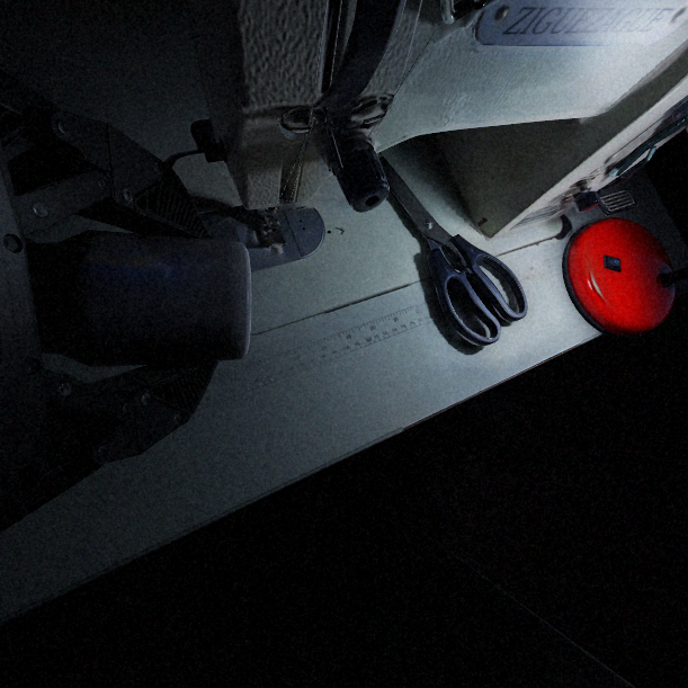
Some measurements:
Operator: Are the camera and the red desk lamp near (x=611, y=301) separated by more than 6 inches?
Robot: Yep
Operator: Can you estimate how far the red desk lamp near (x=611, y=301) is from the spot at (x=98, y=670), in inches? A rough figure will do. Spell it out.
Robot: Fifty-one inches
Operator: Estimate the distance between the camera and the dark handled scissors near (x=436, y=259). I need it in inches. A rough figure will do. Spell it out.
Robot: Twelve inches
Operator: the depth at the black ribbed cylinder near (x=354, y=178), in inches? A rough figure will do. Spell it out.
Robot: Six inches
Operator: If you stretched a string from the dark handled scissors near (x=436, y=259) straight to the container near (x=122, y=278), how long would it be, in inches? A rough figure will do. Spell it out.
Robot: Ten inches
